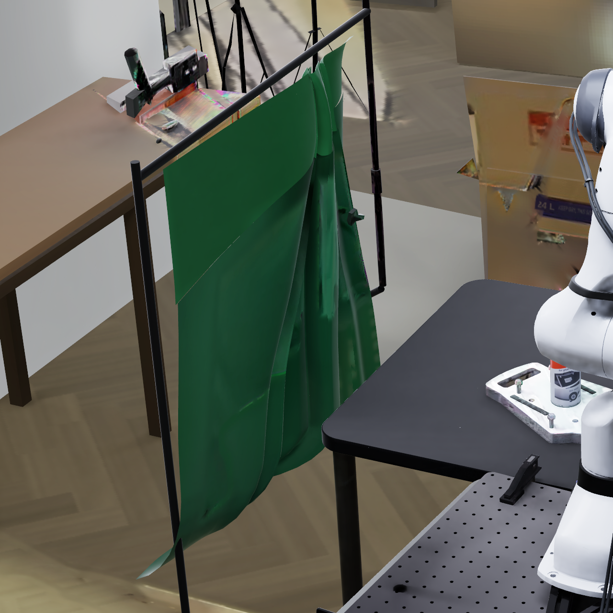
How much distance separates the camera from point <602, 238> in centimetres?
Answer:
Estimated at 257 centimeters.
Can you tell how much farther the camera is from point <504, 369> than from point <483, 551> in centimetres?
Answer:
Estimated 56 centimeters.
please estimate depth for point <607, 278>
Report lengths in centimetres.
Answer:
Close to 258 centimeters.
